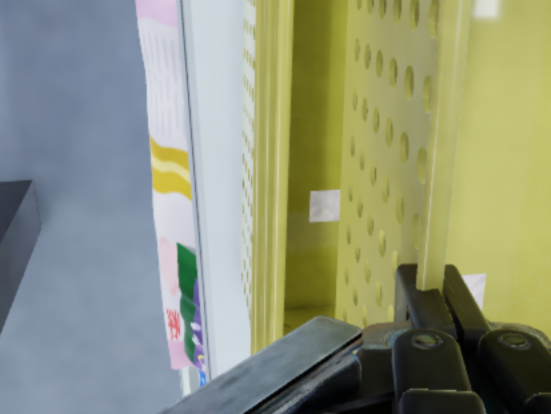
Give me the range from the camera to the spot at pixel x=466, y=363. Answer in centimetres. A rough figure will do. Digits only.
13
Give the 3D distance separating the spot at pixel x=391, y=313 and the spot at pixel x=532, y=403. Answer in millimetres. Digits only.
93
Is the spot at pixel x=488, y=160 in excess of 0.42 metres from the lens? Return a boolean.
False
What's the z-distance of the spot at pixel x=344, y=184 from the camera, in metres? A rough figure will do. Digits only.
0.25
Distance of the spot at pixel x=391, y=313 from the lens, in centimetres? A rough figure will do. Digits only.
19
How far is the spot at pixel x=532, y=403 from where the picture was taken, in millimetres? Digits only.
98
